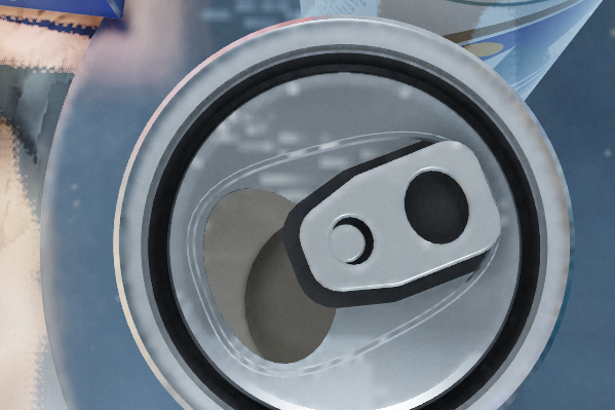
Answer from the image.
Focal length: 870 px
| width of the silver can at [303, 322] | 5 cm |
